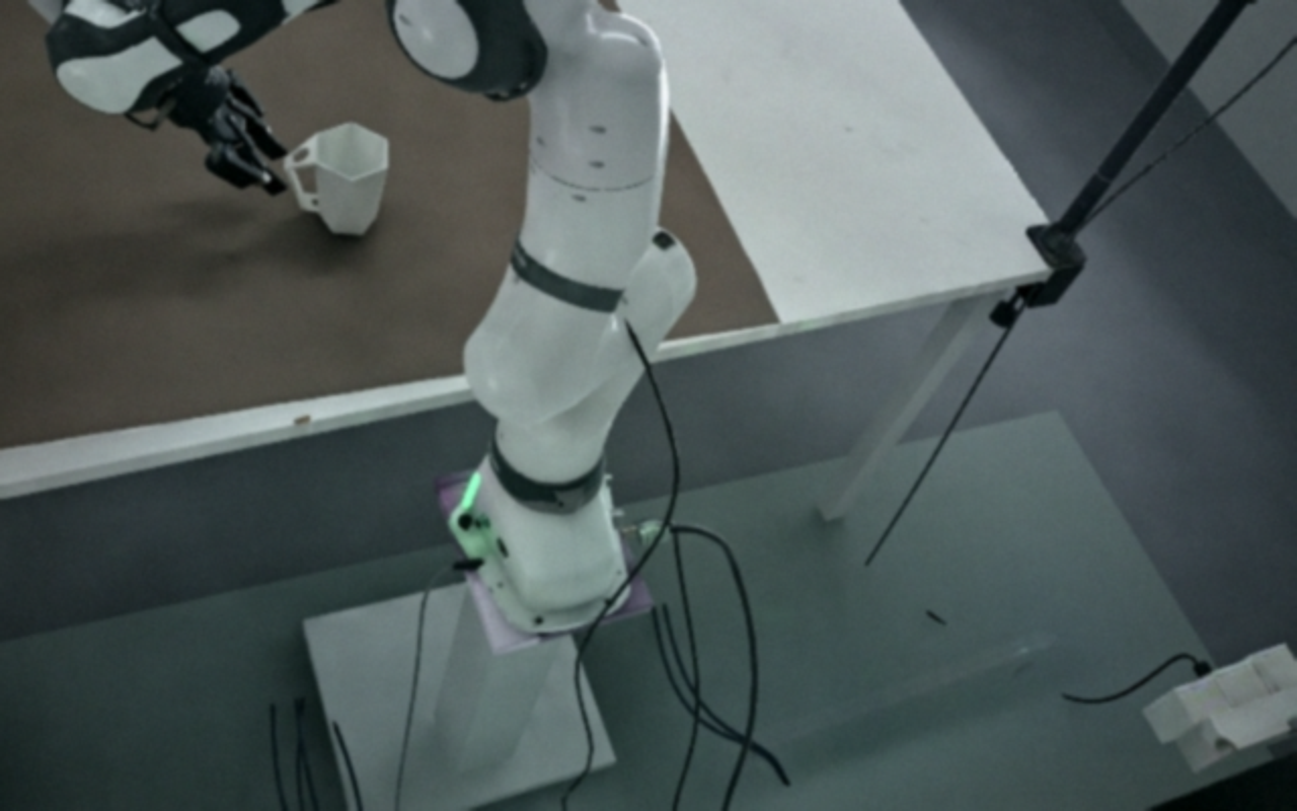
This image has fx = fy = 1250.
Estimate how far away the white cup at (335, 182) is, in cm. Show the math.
Actual span ≈ 11.7 cm
Endpoints: (335, 128), (335, 233)
Span in the image = 233 − 128 = 105 px
Distance = focal length × actual span ÷ span in the image = 1250 × 11.7 ÷ 105 = 139.3 cm
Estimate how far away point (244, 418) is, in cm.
126.6
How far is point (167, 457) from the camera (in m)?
1.23
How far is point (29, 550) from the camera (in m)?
1.91
